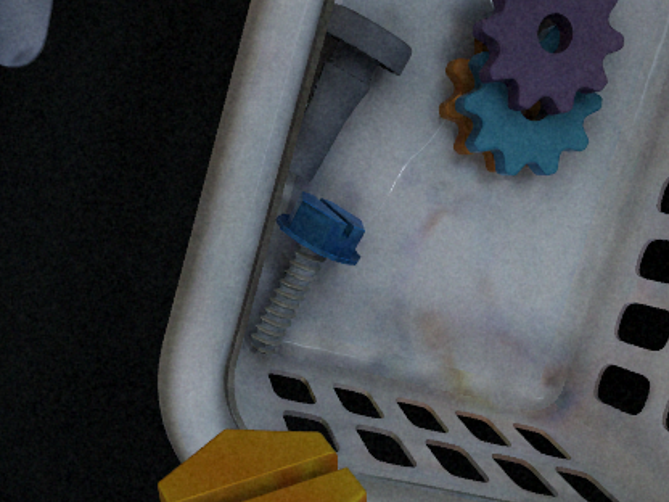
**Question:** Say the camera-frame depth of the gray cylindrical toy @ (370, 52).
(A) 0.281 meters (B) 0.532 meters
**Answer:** A

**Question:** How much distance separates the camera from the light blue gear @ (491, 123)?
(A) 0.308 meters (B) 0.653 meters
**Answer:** A

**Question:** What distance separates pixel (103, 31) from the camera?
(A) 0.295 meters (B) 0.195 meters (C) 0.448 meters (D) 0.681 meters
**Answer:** A

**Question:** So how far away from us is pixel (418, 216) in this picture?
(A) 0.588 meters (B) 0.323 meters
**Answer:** B

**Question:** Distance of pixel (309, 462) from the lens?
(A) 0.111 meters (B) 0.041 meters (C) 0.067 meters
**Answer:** A

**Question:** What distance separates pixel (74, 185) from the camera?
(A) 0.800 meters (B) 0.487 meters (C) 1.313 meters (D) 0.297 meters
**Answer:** D

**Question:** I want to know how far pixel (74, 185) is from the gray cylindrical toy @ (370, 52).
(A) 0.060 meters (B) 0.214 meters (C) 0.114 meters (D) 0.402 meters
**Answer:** C

